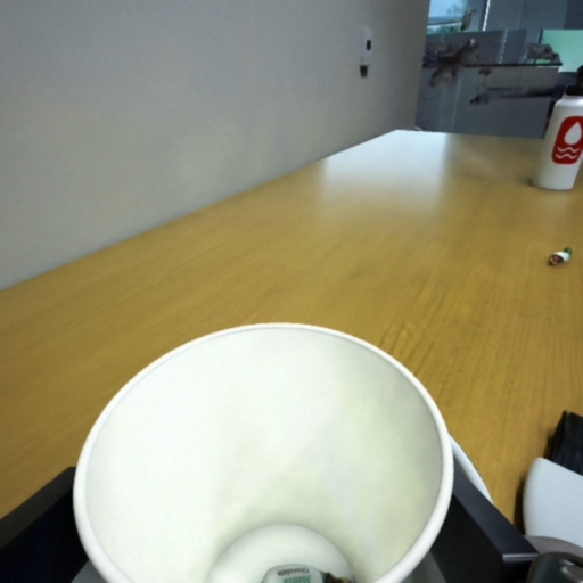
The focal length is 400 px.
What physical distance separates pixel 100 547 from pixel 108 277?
0.585m

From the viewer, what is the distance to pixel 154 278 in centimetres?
59.8

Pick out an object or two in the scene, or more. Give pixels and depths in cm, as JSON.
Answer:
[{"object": "white water bottle", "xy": [569, 131], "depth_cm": 94.0}]

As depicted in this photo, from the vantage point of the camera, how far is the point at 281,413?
0.498ft

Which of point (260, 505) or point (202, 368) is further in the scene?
point (260, 505)

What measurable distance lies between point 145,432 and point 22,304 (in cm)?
52.5

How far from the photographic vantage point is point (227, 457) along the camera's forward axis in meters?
0.153

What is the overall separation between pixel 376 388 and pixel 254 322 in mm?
372

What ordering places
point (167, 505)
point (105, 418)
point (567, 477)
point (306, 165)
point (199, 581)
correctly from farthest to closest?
point (306, 165), point (567, 477), point (199, 581), point (167, 505), point (105, 418)

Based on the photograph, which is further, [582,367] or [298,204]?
[298,204]

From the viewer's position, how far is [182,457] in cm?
13.6

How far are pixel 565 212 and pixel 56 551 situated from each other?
103.4 centimetres

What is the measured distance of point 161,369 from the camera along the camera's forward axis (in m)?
0.121

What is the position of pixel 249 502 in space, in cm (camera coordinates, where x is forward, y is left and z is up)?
(16.7, 1.8, -8.9)

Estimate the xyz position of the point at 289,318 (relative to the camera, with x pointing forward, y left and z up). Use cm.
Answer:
(50.1, 0.2, -3.4)

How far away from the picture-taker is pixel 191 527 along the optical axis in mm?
145

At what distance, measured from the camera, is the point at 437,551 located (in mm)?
95

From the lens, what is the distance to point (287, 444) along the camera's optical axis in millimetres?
158
